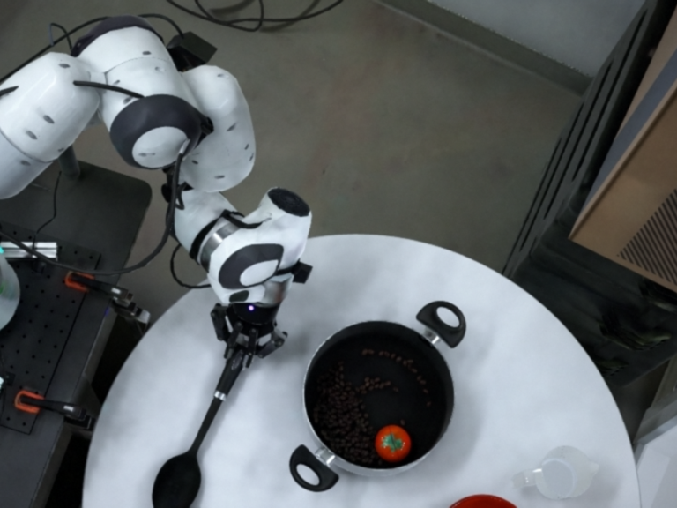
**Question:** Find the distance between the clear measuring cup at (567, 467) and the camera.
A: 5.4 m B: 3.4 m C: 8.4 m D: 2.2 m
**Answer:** D

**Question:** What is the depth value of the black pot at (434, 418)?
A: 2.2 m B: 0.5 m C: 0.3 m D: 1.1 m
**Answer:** A

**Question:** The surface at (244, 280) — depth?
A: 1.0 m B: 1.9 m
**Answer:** B

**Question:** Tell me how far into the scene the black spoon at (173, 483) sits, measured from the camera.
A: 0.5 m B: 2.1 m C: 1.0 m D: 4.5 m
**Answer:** B

